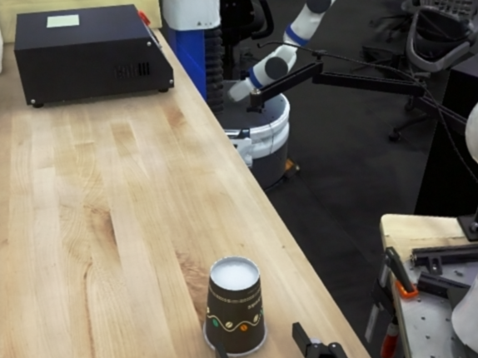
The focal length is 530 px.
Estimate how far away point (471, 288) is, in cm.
81.3
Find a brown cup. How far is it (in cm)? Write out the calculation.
Location: (244, 325)
Edge pixels: (235, 256), (235, 356)
Size in the image = 356 − 256 = 100 px
Real size ≈ 12.8 cm
Distance from the camera = focal length × real size / size in the image = 530 × 12.8 / 100 = 67.8 cm
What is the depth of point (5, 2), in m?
1.559
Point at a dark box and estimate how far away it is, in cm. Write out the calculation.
Location: (92, 52)
Edge pixels: (16, 62), (160, 44)
Size in the image = √((160 − 16)² + (62 − 44)²) = 145 px
Real size ≈ 32.5 cm
Distance from the camera = focal length × real size / size in the image = 530 × 32.5 / 145 = 118.8 cm
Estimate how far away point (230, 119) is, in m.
2.328
